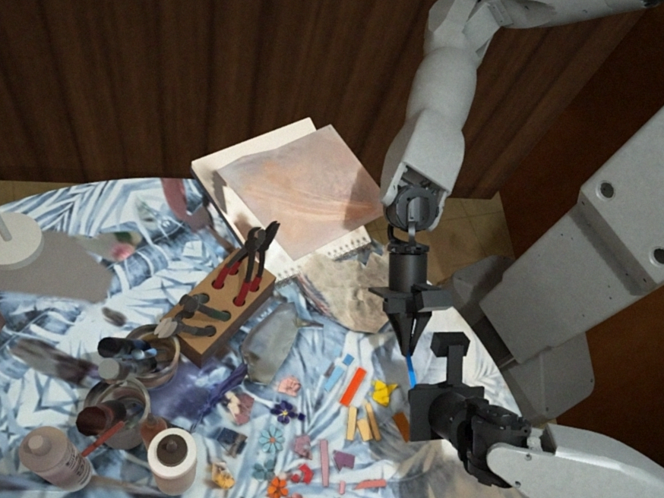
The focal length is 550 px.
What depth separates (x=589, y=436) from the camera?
572mm

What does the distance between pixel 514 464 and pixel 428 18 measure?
30.78 inches

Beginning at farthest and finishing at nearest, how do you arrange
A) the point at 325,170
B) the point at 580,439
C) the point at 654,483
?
1. the point at 325,170
2. the point at 580,439
3. the point at 654,483

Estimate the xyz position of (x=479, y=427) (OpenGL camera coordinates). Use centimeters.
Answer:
(15.4, -18.6, -56.6)

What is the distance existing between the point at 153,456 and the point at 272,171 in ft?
1.94

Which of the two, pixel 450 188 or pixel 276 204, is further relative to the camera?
pixel 276 204

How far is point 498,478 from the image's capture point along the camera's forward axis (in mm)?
548

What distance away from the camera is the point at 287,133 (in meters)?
1.13

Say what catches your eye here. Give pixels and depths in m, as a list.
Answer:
- white spiral notebook (220, 195): 1.017 m
- cylindrical container (67, 474): 0.665 m
- white bottle (169, 485): 0.691 m
- pale pinkish sheet (290, 191): 1.054 m

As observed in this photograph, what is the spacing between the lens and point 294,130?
1.14 meters

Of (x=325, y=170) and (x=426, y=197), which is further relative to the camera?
(x=325, y=170)

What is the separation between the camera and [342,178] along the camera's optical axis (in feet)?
3.61

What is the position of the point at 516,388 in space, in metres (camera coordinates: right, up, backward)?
(0.509, -0.385, -1.503)

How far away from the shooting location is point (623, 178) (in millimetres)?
775

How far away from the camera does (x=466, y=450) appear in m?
0.63

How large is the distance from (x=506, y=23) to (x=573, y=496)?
787 millimetres

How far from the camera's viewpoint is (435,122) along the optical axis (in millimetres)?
832

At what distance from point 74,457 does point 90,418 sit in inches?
1.87
